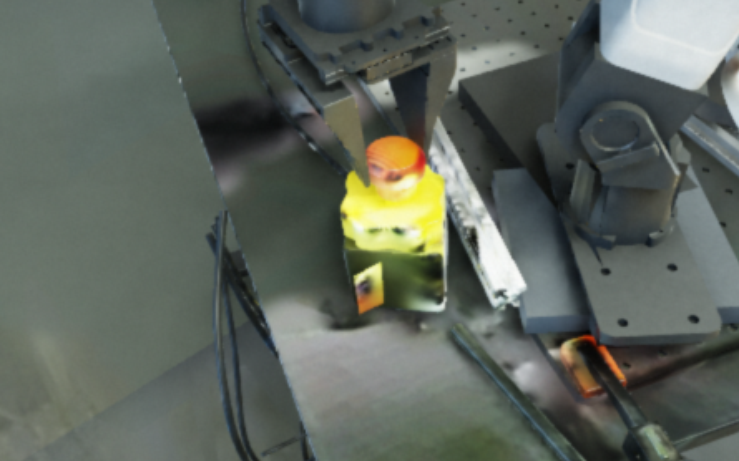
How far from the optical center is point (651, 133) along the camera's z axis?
1.403ft

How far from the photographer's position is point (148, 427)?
1571 mm

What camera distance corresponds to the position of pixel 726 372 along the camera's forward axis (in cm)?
50.4

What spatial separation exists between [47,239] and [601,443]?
182.8 cm

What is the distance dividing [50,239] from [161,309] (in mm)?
452

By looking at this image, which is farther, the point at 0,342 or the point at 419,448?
the point at 0,342

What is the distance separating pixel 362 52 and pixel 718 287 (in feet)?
0.915

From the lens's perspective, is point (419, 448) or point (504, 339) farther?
point (504, 339)

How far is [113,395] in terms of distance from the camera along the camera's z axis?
5.331 ft

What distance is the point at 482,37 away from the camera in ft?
2.461

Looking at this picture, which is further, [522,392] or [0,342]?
[0,342]

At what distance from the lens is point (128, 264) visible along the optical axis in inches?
74.32

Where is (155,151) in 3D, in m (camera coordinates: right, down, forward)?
(-0.667, -0.243, 2.187)

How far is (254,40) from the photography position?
31.32 inches

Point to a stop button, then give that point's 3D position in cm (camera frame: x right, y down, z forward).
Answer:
[397,231], at (1.5, 0.0, 48.0)

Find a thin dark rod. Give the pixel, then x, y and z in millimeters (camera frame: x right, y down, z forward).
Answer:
(508, 387), at (86, 101, 490)

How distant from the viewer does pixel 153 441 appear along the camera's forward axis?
1546 millimetres

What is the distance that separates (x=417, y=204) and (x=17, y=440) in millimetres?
1432

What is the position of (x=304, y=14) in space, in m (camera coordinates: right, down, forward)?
(-0.041, -0.128, 0.431)
